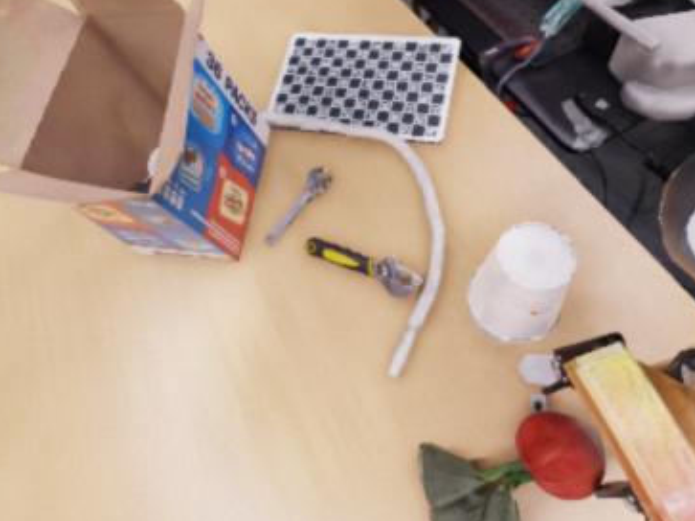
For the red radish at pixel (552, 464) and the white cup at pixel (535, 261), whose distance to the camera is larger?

red radish

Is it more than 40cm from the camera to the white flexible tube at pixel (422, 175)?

yep

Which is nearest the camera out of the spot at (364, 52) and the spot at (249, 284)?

spot at (249, 284)

